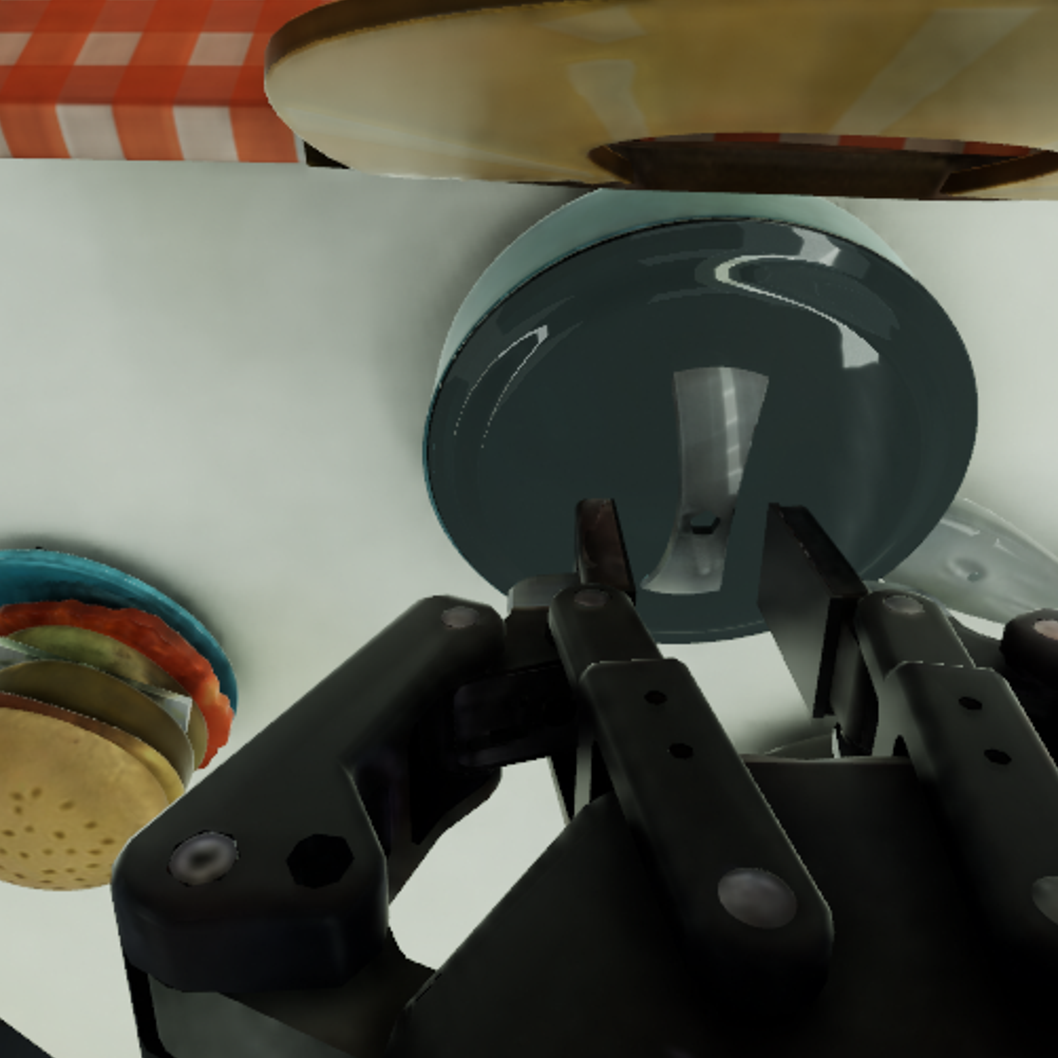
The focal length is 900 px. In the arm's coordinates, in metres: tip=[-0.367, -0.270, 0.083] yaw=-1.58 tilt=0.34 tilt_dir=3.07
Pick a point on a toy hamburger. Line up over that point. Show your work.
Toy hamburger: pixel (70, 723)
Spot straight below the gripper: (681, 522)
Gap right in the image ≈ -0.145 m
Gap up in the image ≈ -0.076 m
Image right, in the arm's axes = (cos(yaw), sin(yaw)) = (cos(-1.58), sin(-1.58)) = (-0.009, -1.000)
Image up, in the arm's axes = (-sin(yaw), cos(yaw)) = (1.000, -0.009)
Move = gap right · image right + gap up · image up = -0.145 · (-0.009, -1.000) + (-0.076) · (1.000, -0.009) = (-0.075, 0.146) m
New position = tip + move = (-0.367, -0.270) + (-0.075, 0.146) = (-0.442, -0.124) m
Distance to move = √((-0.075)² + 0.146²) = 0.164 m
Lined up already (within 0.02 m)? 0.164 ≥ 0.02, so no
